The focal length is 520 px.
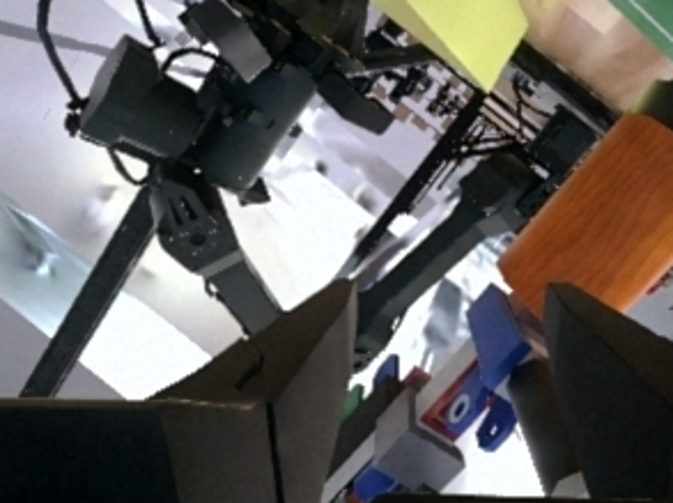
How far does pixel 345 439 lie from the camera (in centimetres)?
27.3

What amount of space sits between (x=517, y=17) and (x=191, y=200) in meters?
0.300

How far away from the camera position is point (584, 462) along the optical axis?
0.273ft

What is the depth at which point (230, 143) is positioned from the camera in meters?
0.409

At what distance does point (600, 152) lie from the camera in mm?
170

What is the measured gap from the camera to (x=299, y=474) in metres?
0.075

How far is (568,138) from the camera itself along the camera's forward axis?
0.525m

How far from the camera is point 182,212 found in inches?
16.38

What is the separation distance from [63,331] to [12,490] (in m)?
0.817

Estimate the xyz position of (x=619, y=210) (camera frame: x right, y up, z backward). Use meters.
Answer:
(0.091, 0.013, -0.156)

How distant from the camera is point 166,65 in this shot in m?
0.420

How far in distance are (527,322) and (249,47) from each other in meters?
0.261

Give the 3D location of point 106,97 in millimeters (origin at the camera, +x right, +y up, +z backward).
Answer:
(-143, 99, -358)

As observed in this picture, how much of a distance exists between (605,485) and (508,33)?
0.420m

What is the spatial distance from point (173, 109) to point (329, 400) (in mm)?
337

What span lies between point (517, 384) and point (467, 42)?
29.7cm

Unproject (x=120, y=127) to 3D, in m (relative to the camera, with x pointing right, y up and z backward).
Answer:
(-0.142, 0.084, -0.377)

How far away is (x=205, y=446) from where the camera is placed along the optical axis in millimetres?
48
